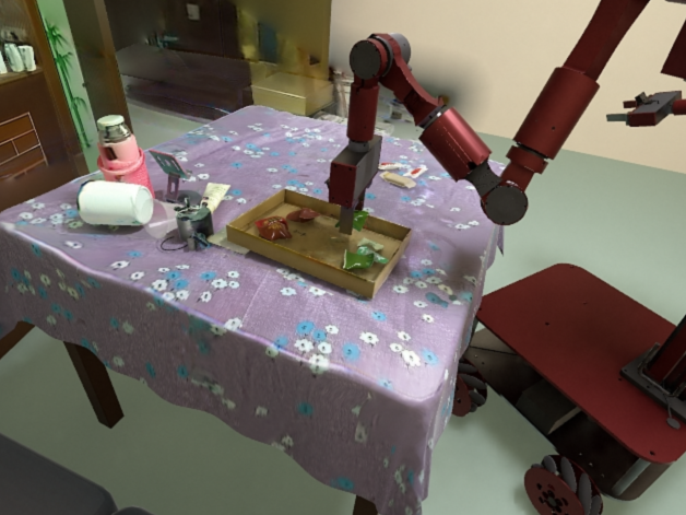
### What is the direct line distance between the clear plastic cup at x=161, y=212 and the white cylinder at x=129, y=203?
~6.8 centimetres

### How distant is the cream coloured squeeze tube at x=217, y=191 from the motor at x=188, y=217?
Approximately 17.3 centimetres.

### How much distance separates the camera from the motor at x=188, y=217?
I'd estimate 80.1 centimetres.

### I want to know how far the clear plastic cup at x=161, y=212 is from the camera.
Estimated at 85.6 centimetres.

### what is distance between the phone stand at x=173, y=175 and the green packet at x=368, y=260
46.8 centimetres

### Distance of the white cylinder at x=129, y=203 from the lens?
Close to 80.0 centimetres.

